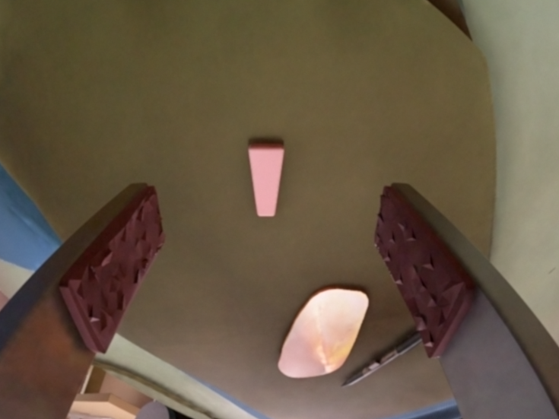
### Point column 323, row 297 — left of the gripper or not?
No.

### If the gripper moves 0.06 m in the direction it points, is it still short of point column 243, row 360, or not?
Yes.

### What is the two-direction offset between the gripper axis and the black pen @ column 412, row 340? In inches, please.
4.6 in right, 5.8 in down.

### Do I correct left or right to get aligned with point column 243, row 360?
Left.

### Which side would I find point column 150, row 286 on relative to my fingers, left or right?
Left.

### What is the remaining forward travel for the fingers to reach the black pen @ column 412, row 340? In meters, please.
0.076 m.

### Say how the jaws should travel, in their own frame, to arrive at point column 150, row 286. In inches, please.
2.9 in left, 3.2 in down, 2.6 in forward.

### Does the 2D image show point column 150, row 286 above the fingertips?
No.

